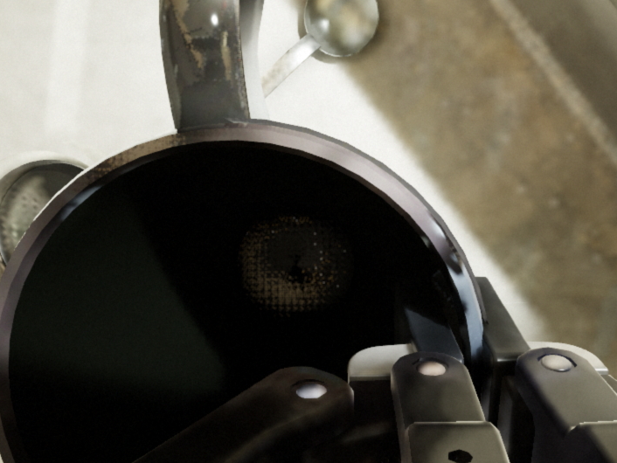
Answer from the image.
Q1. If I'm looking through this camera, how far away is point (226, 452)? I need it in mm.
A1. 101 mm

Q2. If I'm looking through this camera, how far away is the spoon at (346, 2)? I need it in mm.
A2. 424 mm

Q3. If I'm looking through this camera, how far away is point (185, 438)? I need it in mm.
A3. 105 mm

